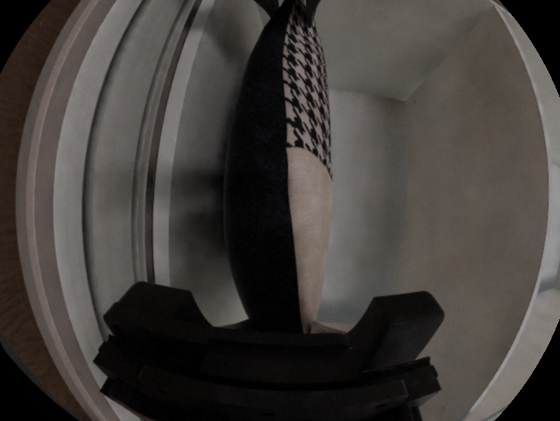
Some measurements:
Operator: How far is the patchwork cushion at (x=269, y=240) from me, looking through this camera?
(A) 7 cm
(B) 47 cm
(C) 13 cm
(D) 25 cm
Robot: (C) 13 cm
Operator: Which is closer to the camera if you compare the spot at (x=326, y=180) and the spot at (x=441, y=291)?
(A) the spot at (x=326, y=180)
(B) the spot at (x=441, y=291)
Robot: (A) the spot at (x=326, y=180)
Operator: Estimate how far from the lens the spot at (x=447, y=341) is.
(A) 6 cm
(B) 12 cm
(C) 26 cm
(D) 3 cm
Robot: (C) 26 cm
Operator: Depth of the spot at (x=436, y=55) from the viewer?
(A) 15 cm
(B) 29 cm
Robot: (B) 29 cm
Operator: Estimate the real-world distance between the spot at (x=362, y=141) and the patchwork cushion at (x=269, y=240).
(A) 56 cm
(B) 110 cm
Robot: (A) 56 cm
